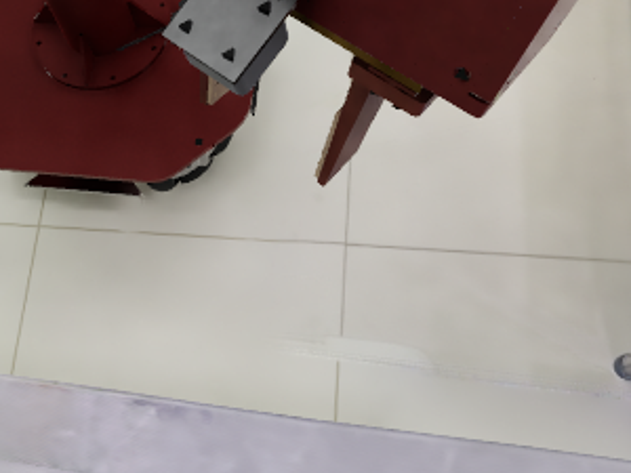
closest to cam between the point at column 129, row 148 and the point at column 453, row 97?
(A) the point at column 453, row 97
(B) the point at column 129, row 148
(A) the point at column 453, row 97
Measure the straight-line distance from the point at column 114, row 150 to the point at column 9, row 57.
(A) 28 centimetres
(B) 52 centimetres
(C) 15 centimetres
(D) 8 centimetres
(A) 28 centimetres
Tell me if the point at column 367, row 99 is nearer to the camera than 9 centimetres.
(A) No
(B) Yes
(A) No
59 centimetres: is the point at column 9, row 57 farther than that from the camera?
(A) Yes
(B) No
(A) Yes
